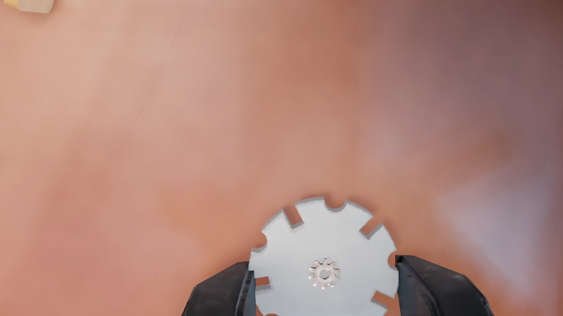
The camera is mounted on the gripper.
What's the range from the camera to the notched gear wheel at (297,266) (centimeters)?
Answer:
about 11.8 cm
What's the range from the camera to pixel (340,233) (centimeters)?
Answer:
about 11.6 cm
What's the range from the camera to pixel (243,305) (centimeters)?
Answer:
about 9.4 cm
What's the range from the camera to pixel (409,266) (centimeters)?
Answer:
about 11.2 cm
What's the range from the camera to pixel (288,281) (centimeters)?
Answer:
about 11.8 cm
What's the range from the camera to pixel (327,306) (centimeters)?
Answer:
about 11.9 cm
